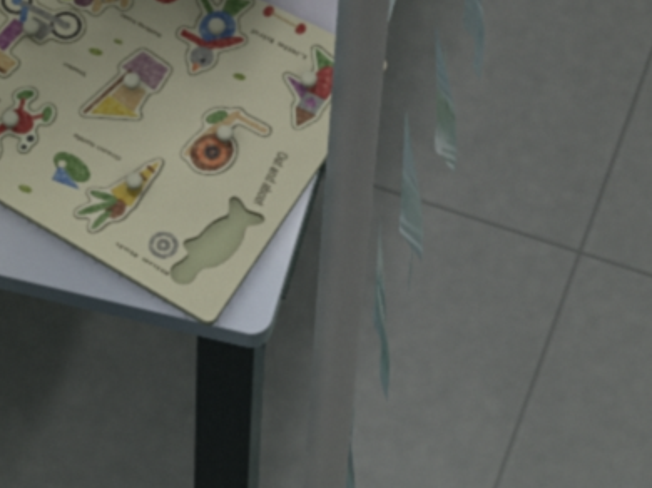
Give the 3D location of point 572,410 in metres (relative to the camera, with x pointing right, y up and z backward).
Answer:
(0.199, -0.134, -3.988)

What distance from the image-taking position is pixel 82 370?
157.09 inches

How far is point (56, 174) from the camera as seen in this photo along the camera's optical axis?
323.3 centimetres

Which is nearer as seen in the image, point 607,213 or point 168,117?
point 168,117

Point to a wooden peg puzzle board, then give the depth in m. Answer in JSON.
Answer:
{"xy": [203, 264], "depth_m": 3.212}

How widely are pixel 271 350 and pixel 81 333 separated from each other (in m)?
0.155

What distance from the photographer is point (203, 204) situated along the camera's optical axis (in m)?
3.227

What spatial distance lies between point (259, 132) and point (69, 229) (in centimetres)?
14.3

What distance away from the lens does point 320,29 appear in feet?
10.779

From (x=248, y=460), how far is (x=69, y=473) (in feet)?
1.645

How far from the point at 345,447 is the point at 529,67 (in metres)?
1.317

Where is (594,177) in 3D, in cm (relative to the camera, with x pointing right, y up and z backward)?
(22.1, 5.4, -407.9)

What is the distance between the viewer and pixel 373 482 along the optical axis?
3956 millimetres

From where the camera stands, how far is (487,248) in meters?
4.049

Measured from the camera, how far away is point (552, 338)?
4015mm

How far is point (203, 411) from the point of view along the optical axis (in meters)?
3.415

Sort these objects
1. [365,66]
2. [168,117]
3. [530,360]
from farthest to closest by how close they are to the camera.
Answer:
[530,360]
[168,117]
[365,66]

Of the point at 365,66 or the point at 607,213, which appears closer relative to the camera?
the point at 365,66
